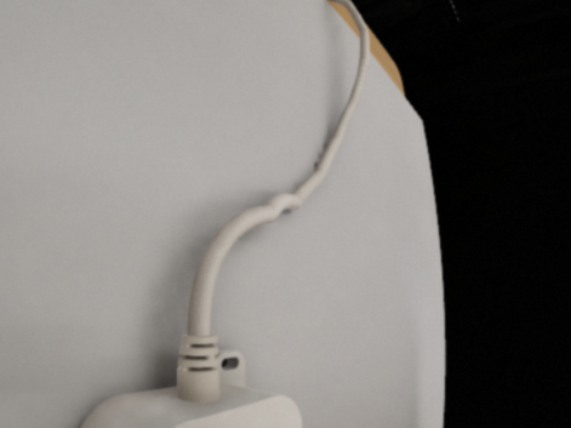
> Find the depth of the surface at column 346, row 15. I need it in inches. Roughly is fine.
about 16 inches
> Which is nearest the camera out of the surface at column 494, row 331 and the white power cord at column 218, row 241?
the white power cord at column 218, row 241
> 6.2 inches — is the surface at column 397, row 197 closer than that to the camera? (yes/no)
no
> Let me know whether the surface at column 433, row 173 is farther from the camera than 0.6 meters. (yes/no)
yes
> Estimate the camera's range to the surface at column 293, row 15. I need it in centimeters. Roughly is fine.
about 24 centimeters
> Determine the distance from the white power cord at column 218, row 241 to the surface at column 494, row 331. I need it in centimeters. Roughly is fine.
about 138 centimeters
